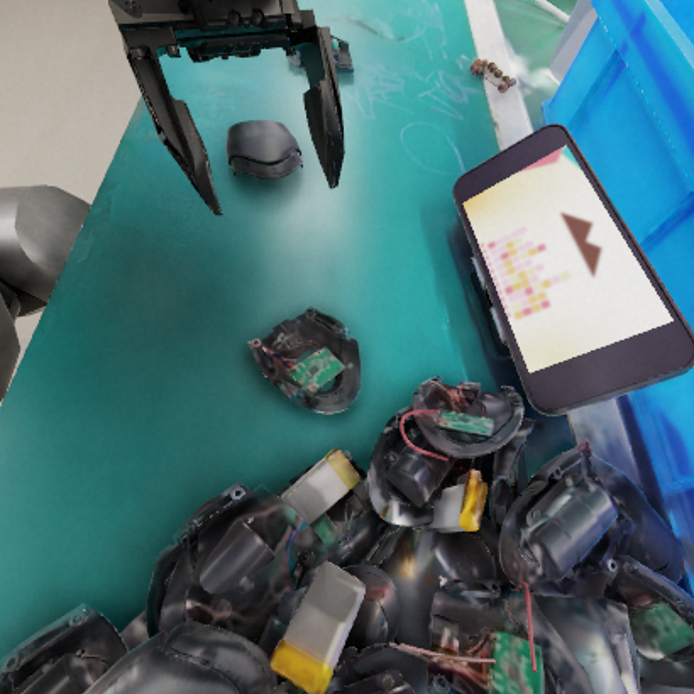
Work out how far the open plastic casing at [498, 666] is from point [33, 166]. Use millimeters. The distance is about 1621 mm.
Work out how far point [667, 693] is from the black phone at [534, 239]. Use millimeters. The distance is about 232 mm.
Work out how far point [136, 567] is from point [11, 77]. Use millimeters. The distance is about 1906 mm.
